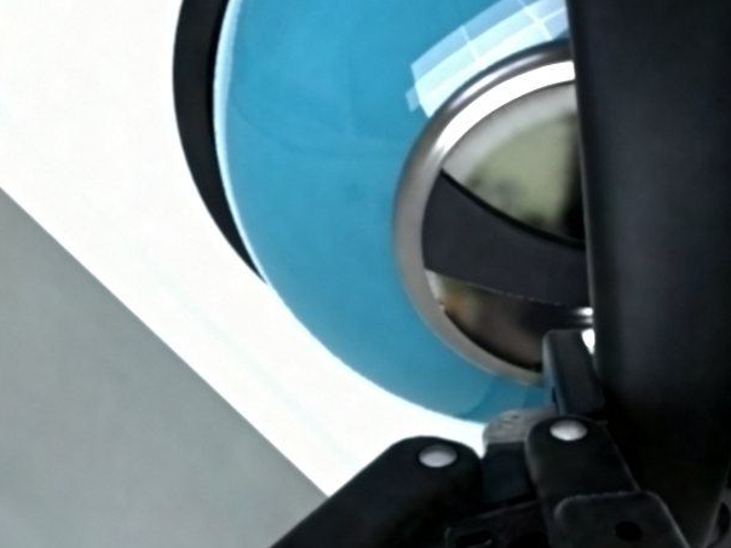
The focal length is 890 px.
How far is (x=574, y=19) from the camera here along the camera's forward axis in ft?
0.447

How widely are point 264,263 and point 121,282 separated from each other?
0.179 meters

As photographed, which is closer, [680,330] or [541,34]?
[680,330]

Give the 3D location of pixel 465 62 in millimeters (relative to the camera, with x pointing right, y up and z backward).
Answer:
(22, 46, -193)

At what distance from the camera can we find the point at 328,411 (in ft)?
1.482

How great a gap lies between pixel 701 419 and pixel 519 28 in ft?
0.314

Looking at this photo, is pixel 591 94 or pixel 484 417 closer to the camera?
pixel 591 94

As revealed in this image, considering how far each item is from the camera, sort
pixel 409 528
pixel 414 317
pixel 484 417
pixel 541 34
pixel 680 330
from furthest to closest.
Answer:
1. pixel 484 417
2. pixel 414 317
3. pixel 541 34
4. pixel 680 330
5. pixel 409 528

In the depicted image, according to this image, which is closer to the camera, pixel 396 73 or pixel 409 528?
pixel 409 528

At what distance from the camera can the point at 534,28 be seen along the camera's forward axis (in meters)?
0.188

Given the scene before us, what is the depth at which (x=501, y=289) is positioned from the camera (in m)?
0.198

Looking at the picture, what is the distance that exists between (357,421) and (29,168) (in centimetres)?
19.3

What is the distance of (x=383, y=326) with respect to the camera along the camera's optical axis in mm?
234

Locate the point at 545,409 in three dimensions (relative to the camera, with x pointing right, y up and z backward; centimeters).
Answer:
(2.8, -2.1, -13.7)

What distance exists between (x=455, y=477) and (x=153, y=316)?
329 millimetres

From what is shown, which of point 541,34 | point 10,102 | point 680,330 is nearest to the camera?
point 680,330

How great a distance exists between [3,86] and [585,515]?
1.131 feet

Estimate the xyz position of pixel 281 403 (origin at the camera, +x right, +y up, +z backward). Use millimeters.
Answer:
(-41, -64, -445)

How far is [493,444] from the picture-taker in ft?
0.423

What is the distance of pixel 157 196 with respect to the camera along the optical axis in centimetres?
39.6

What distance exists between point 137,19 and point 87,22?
0.020m

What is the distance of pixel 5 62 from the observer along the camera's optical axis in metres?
0.370

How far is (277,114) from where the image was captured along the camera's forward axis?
0.220 metres
